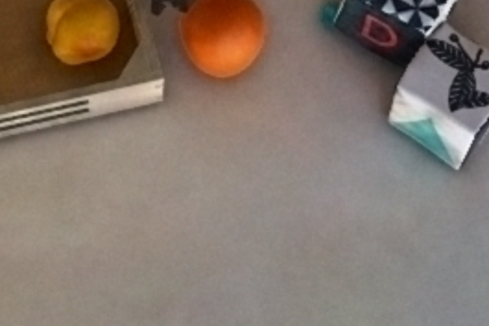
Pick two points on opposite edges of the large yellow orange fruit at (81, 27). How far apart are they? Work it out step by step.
Real size ~ 5.8 cm
Opposite edges: (48, 27), (119, 27)
Size in pixels = 119 - 48 = 71 px
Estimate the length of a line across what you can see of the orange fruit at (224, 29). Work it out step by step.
Real size ~ 7.2 cm
Opposite edges: (193, 60), (254, 0)
Size in pixels = sqrt((254 - 193)**2 + (60 - 0)**2) = 86 px
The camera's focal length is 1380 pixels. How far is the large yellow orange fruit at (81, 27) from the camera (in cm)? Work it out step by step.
Distance = focal length * real size / size in pixels = 1380 * 5.8 / 71 = 112.7 cm
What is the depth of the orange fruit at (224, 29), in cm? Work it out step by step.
Distance = focal length * real size / size in pixels = 1380 * 7.2 / 86 = 115.5 cm
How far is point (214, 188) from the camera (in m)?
1.156
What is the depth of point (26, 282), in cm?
110.5
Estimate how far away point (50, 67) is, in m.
1.166
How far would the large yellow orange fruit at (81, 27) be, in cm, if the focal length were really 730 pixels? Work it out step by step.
Distance = focal length * real size / size in pixels = 730 * 5.8 / 71 = 59.6 cm
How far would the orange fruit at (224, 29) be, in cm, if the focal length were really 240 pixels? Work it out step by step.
Distance = focal length * real size / size in pixels = 240 * 7.2 / 86 = 20.1 cm
